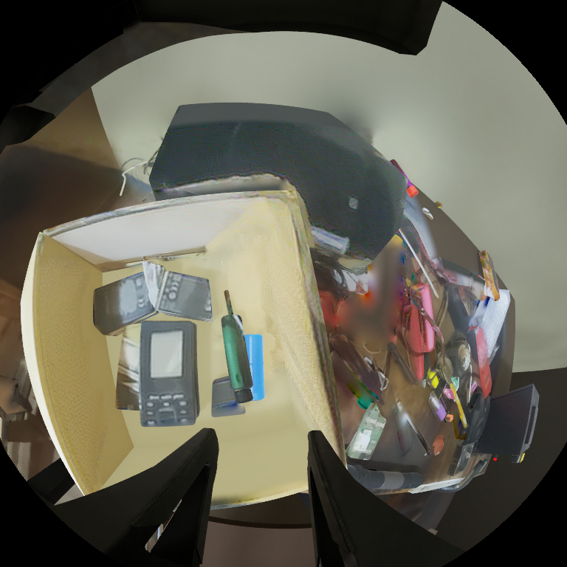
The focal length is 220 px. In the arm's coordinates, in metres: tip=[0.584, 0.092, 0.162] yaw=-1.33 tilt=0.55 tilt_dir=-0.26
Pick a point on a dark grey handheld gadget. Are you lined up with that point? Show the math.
Dark grey handheld gadget: at (173, 408)
Spot straight below the gripper: (238, 389)
Gap right in the picture ≈ -0.057 m
Gap up in the picture ≈ -0.019 m
Picture right, in the arm's axes = (cos(yaw), sin(yaw)) = (cos(-1.33), sin(-1.33)) = (0.238, -0.971)
Picture up, in the arm's axes = (-sin(yaw), cos(yaw)) = (0.971, 0.238)
Move = gap right × picture right + gap up × picture up = -0.057 × (0.238, -0.971) + (-0.019) × (0.971, 0.238) = (-0.032, 0.051) m
Goal = tip + move = (0.584, 0.092) + (-0.032, 0.051) = (0.552, 0.143) m
Length of the move = √((-0.032)² + 0.051²) = 0.060 m
Lined up (within 0.02 m)? 0.060 ≥ 0.02, so no
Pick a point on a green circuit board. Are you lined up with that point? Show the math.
Green circuit board: at (364, 441)
Spot straight below the gripper: (238, 389)
Gap right in the picture ≈ 0.152 m
Gap up in the picture ≈ -0.090 m
Picture right, in the arm's axes = (cos(yaw), sin(yaw)) = (cos(-1.33), sin(-1.33)) = (0.238, -0.971)
Picture up, in the arm's axes = (-sin(yaw), cos(yaw)) = (0.971, 0.238)
Move = gap right × picture right + gap up × picture up = 0.152 × (0.238, -0.971) + (-0.090) × (0.971, 0.238) = (-0.051, -0.169) m
Goal = tip + move = (0.584, 0.092) + (-0.051, -0.169) = (0.533, -0.077) m
Length of the move = √((-0.051)² + (-0.169)²) = 0.177 m
Lined up (within 0.02 m)? 0.177 ≥ 0.02, so no
